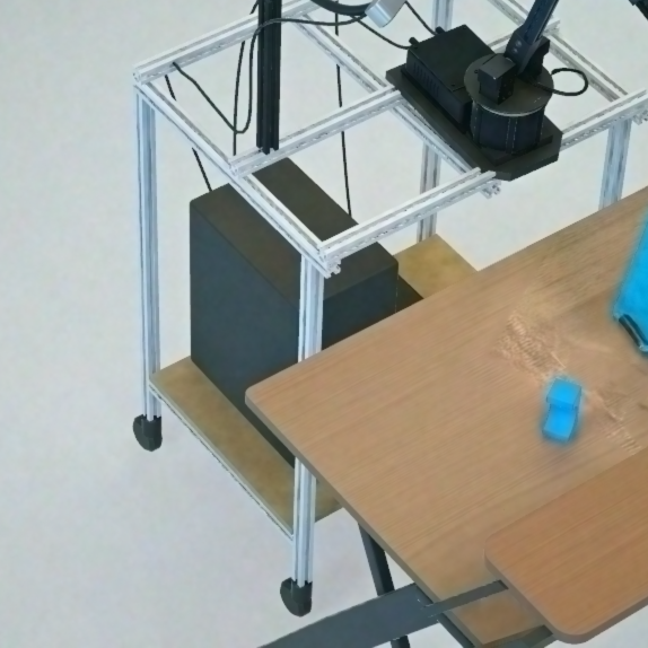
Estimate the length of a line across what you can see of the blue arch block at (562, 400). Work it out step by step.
True span ≈ 6.7 cm
Endpoints: (558, 439), (565, 380)
Apparent span = √((565 − 558)² + (439 − 380)²) = 59 px
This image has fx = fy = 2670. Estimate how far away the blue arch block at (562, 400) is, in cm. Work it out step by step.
Distance from the camera = focal length × true span / apparent span = 2670 × 6.7 / 59 = 303.2 cm
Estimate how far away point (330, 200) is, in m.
3.48
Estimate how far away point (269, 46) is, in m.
3.08
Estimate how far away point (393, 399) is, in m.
2.89
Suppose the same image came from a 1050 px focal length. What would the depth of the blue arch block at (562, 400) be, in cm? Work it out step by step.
Distance from the camera = focal length × true span / apparent span = 1050 × 6.7 / 59 = 119.2 cm
